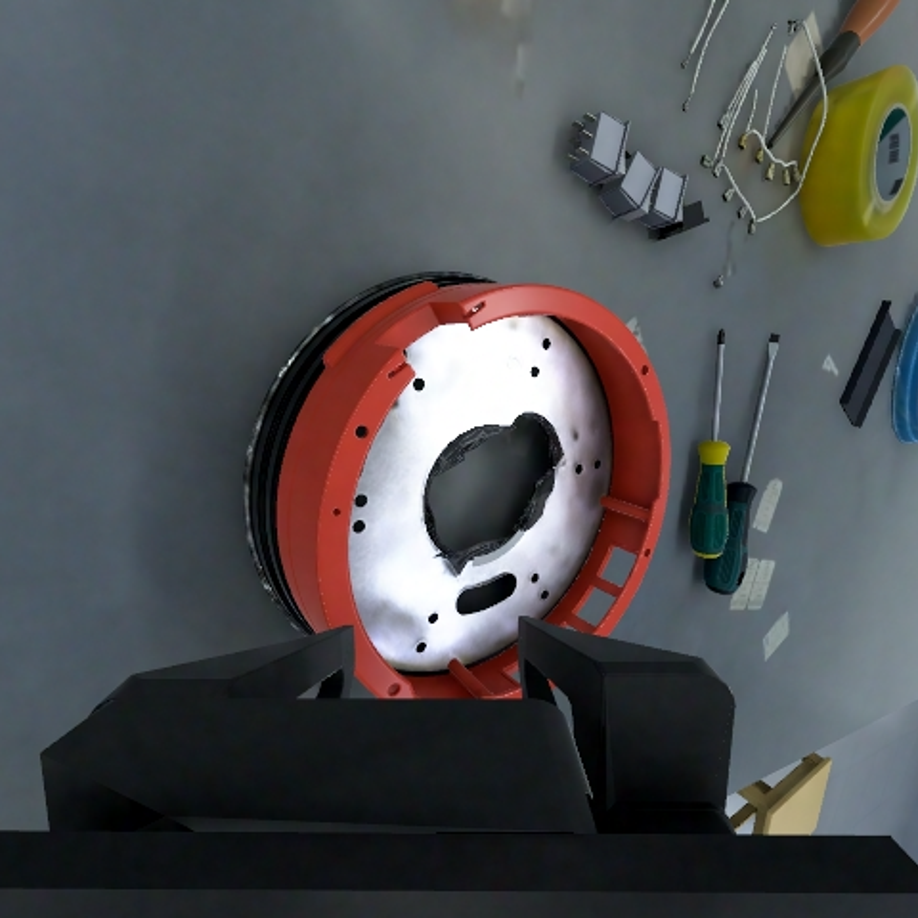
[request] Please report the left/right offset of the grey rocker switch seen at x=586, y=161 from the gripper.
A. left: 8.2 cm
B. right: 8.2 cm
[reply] B
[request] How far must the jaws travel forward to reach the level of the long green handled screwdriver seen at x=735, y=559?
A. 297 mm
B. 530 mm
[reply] A
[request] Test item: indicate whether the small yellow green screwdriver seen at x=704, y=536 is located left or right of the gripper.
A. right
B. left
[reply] A
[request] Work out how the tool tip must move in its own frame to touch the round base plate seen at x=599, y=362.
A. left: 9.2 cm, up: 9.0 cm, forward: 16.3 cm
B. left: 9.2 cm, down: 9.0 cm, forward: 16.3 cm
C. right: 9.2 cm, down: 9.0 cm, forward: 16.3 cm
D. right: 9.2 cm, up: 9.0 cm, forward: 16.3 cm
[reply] D
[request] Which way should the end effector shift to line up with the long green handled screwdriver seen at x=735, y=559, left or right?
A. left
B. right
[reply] B
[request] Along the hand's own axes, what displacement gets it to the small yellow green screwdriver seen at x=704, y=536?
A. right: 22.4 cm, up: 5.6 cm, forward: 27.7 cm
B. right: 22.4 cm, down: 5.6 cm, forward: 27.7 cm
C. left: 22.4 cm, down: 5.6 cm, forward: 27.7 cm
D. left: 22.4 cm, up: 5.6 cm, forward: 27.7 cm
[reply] B
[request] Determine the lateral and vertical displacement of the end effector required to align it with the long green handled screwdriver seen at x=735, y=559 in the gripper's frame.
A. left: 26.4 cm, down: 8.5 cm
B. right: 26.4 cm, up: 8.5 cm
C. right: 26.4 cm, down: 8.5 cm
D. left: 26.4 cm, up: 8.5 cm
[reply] C
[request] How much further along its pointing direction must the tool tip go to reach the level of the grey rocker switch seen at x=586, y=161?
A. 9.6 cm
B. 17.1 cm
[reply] B
